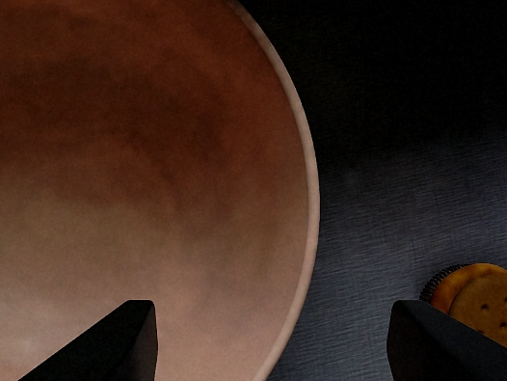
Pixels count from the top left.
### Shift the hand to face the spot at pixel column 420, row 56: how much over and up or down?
Right: 7.4 centimetres, then up: 3.3 centimetres

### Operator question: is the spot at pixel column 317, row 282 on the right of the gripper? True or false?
True

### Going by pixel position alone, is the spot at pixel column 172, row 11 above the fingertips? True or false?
True

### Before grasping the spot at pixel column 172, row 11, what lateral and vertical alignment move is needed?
Left: 2.5 centimetres, then up: 4.9 centimetres

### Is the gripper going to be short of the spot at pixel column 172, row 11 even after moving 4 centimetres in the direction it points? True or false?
True

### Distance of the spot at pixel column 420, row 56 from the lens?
~19.8 centimetres

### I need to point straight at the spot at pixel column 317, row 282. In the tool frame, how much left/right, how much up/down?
Right: 2.8 centimetres, then down: 5.2 centimetres

